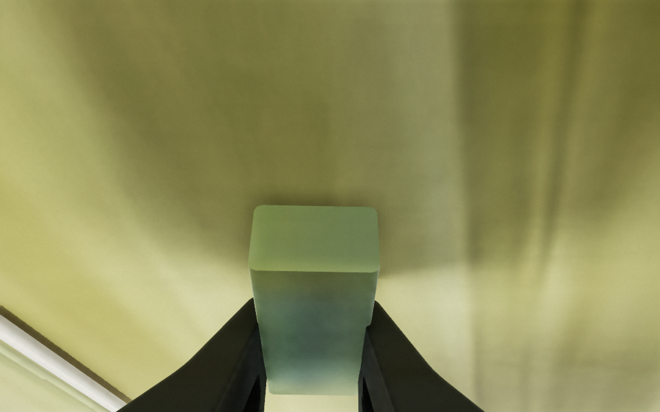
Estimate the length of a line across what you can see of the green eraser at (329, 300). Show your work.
Physical size ~ 1.9 cm
Endpoints: (253, 299), (374, 301)
Size in pixels = sqrt((374 - 253)**2 + (301 - 299)**2) = 121 px
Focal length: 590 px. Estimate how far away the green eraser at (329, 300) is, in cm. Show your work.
Depth = focal length * physical size / size in pixels = 590 * 1.9 / 121 = 9.3 cm
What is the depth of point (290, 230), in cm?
8.9
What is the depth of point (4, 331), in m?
0.143
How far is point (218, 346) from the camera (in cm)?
8.7
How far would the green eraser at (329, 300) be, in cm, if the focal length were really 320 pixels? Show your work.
Depth = focal length * physical size / size in pixels = 320 * 1.9 / 121 = 5.0 cm
